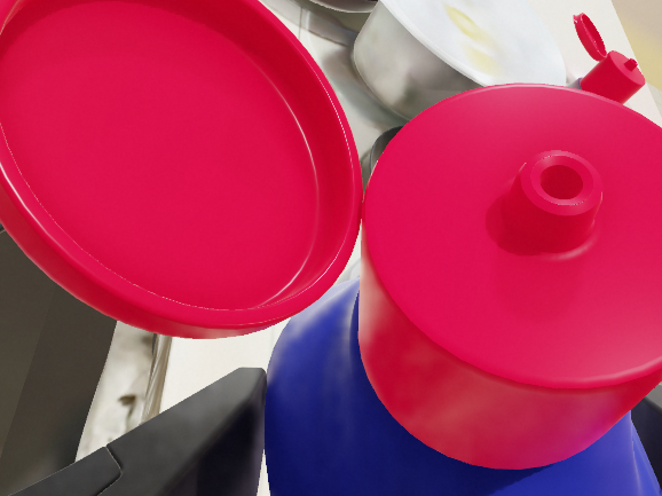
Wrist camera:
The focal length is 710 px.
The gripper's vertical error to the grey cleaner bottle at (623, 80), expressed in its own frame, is 0.032 m up.
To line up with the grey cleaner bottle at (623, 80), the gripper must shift right.
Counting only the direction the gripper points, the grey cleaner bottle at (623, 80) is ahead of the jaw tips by 0.258 m.
